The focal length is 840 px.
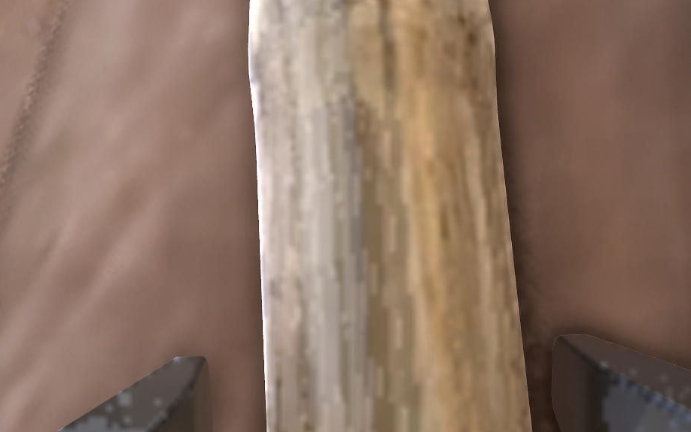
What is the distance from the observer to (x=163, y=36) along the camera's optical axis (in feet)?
0.506

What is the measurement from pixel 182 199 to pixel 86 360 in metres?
0.033

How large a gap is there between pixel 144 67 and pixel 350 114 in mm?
66

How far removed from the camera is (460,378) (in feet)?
0.315

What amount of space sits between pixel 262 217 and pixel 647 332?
0.184ft

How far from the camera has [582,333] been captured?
122 millimetres

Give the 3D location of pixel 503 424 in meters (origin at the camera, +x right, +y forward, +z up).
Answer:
(0.018, 0.098, -0.024)

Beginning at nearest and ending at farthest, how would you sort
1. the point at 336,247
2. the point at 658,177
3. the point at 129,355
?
the point at 336,247, the point at 658,177, the point at 129,355

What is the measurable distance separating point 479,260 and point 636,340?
33 millimetres

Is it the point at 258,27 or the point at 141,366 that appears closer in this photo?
the point at 258,27

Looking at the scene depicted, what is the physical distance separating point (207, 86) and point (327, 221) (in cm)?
5.8

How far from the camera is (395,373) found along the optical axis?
0.095m

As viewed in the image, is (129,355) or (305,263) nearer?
(305,263)

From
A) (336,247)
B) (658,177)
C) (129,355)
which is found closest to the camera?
(336,247)

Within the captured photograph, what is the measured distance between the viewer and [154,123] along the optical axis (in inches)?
5.95

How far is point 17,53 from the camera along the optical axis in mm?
164

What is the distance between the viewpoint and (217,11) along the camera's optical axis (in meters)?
0.152

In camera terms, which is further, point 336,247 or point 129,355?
point 129,355

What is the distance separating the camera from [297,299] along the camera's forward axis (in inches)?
4.02

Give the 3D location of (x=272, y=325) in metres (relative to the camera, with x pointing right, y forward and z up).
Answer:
(-0.009, 0.106, -0.014)

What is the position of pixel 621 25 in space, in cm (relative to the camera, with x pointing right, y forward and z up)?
(4.2, 12.9, 2.9)

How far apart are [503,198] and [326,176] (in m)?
0.025

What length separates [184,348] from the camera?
0.460 feet
